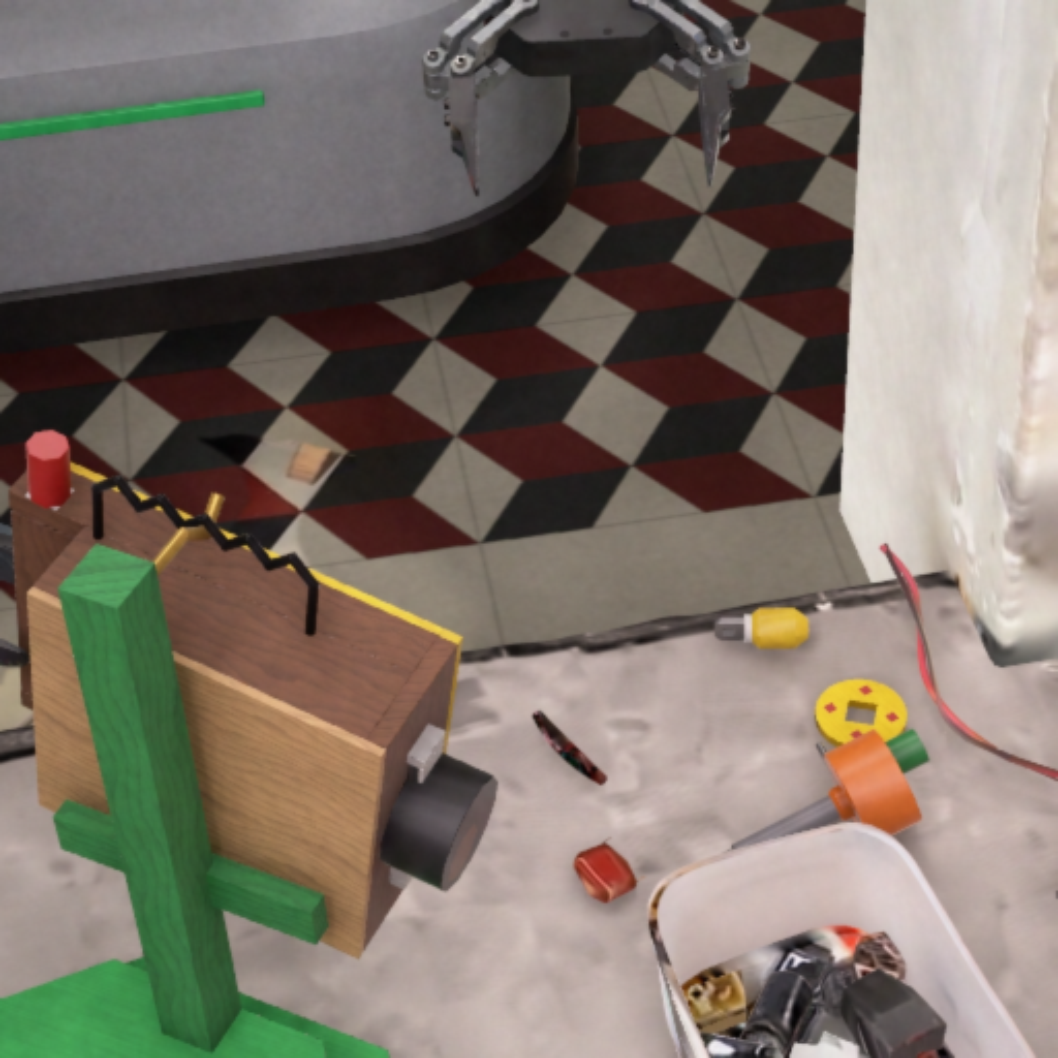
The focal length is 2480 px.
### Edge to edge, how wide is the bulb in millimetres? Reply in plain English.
20 mm, roughly.

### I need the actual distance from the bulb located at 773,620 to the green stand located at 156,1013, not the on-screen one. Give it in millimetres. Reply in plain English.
Straight line: 378 mm.

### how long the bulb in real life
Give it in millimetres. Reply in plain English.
Best guess, 46 mm.

